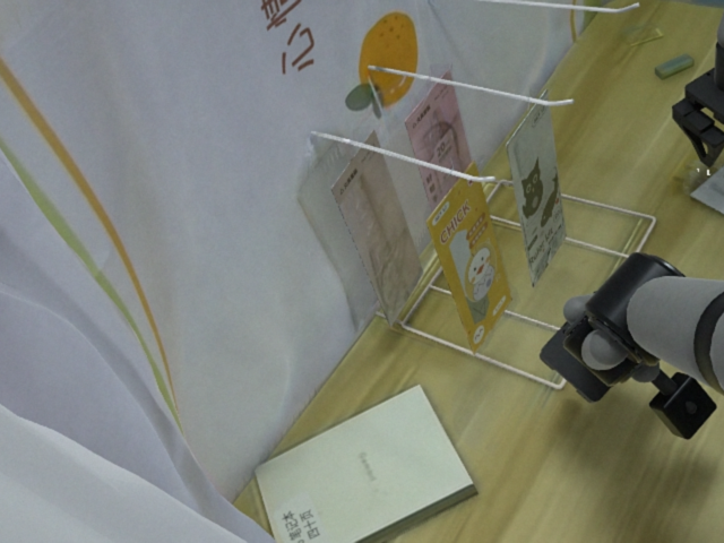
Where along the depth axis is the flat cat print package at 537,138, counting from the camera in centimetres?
80 centimeters
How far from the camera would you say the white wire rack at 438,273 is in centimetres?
102 centimeters
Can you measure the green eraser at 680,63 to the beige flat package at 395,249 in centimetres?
52 centimeters
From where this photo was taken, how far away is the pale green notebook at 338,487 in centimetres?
87 centimeters
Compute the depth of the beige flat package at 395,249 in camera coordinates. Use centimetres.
90 centimeters
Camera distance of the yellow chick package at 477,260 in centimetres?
81 centimeters
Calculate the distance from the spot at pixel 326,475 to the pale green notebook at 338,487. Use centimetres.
2 centimeters
